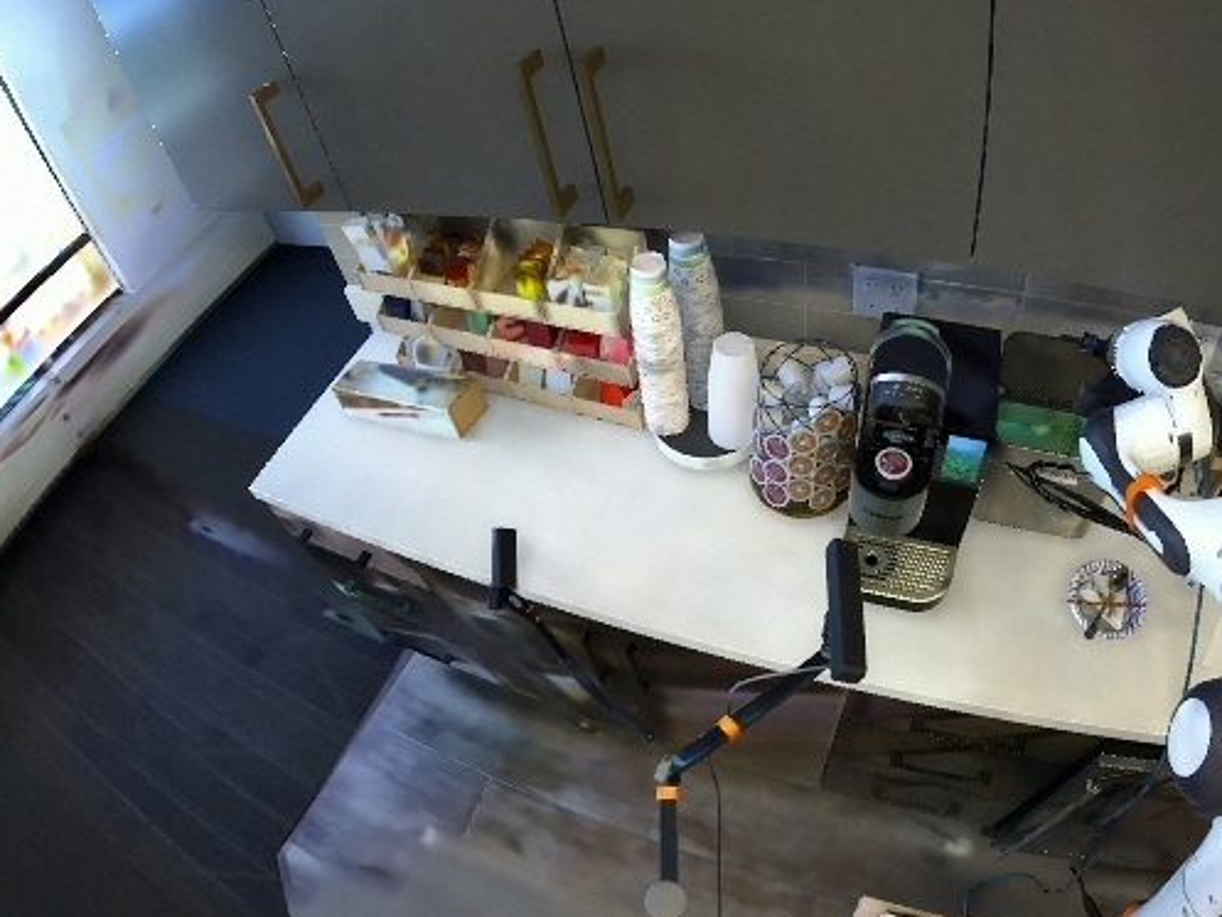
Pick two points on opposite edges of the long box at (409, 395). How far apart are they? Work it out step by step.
True span ≈ 14.2 cm
Opposite edges: (403, 427), (415, 366)
Apparent span = √((415 - 403)² + (427 - 366)²) = 62 px
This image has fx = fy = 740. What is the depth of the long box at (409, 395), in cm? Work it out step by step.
Distance from the camera = focal length × true span / apparent span = 740 × 14.2 / 62 = 169.5 cm
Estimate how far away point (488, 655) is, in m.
1.774
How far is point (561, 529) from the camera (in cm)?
137.4
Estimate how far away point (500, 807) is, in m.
1.792
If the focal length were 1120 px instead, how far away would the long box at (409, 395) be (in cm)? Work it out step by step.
Distance from the camera = focal length × true span / apparent span = 1120 × 14.2 / 62 = 256.5 cm
